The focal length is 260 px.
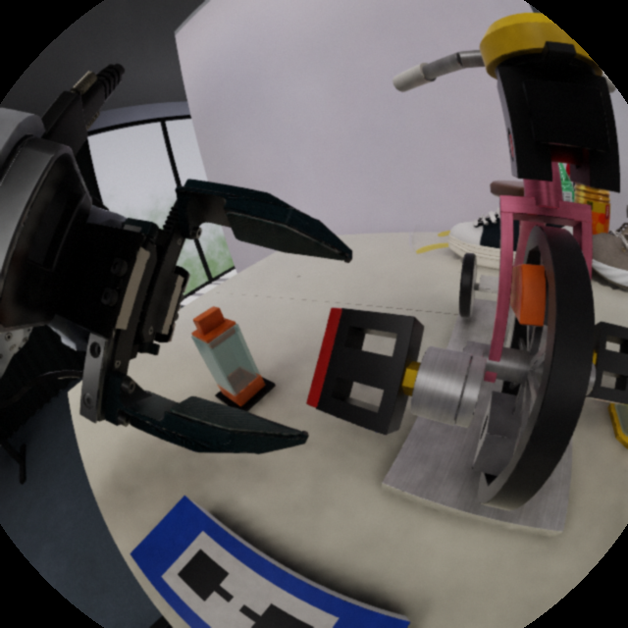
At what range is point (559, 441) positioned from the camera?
0.04 m

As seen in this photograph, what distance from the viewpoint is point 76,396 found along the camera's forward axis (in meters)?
0.30

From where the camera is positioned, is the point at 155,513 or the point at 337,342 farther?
the point at 155,513

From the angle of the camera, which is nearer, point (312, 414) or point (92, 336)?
point (92, 336)

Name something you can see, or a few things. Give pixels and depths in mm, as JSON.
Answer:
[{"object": "clear container", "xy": [225, 363], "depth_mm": 212}, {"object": "black slotted block", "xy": [346, 356], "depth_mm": 106}, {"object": "orange stopper", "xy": [207, 324], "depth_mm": 206}, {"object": "trike", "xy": [475, 444], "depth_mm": 134}]

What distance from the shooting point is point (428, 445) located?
0.478 ft

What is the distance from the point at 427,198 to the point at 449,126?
204 millimetres

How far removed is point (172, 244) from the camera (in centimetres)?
10.2

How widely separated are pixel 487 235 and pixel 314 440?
15.65 inches

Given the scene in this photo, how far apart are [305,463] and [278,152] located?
842 mm

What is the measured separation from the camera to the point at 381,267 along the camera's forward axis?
469 mm

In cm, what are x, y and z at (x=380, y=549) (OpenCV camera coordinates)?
(3.8, 13.6, 10.4)

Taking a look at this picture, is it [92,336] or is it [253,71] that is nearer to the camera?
[92,336]

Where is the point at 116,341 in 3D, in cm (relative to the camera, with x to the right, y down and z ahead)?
(-7.2, 1.0, 7.6)

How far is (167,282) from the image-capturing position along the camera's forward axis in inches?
4.22

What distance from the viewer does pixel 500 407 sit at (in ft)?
0.35

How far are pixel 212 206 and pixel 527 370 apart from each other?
15.6cm

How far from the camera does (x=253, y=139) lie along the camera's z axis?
0.73 metres
